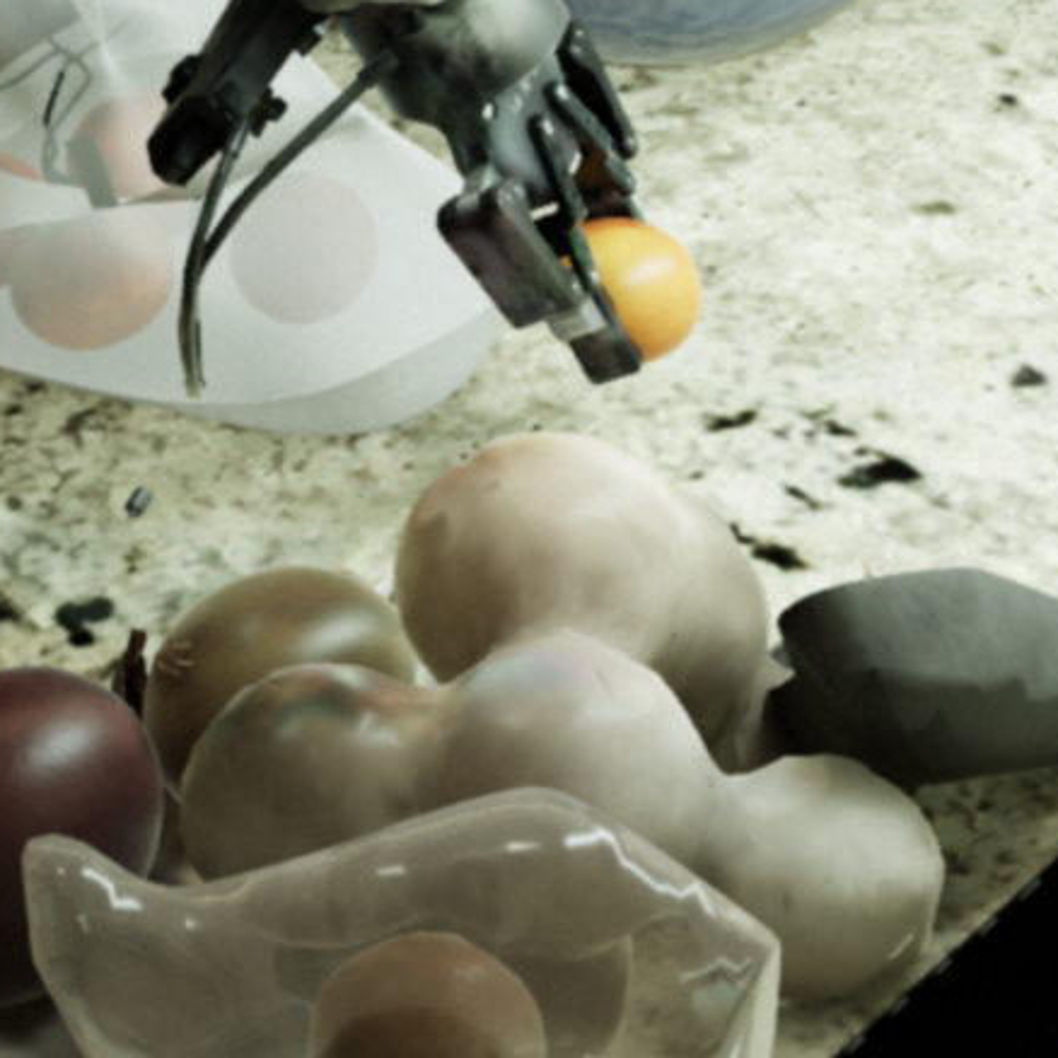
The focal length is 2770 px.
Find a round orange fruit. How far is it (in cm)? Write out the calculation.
Location: (653, 300)
Edge pixels: (623, 217), (681, 345)
Size in pixels = sqrt((681 - 623)**2 + (345 - 217)**2) = 141 px
Actual size ~ 5.3 cm
Depth = focal length * actual size / size in pixels = 2770 * 5.3 / 141 = 104.1 cm
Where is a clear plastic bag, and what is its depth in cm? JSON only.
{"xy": [322, 998], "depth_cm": 69.1}
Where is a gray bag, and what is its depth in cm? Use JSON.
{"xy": [969, 663], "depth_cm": 75.4}
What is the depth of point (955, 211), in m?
1.252
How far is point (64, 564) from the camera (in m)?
1.075
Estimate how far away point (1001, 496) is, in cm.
108.7
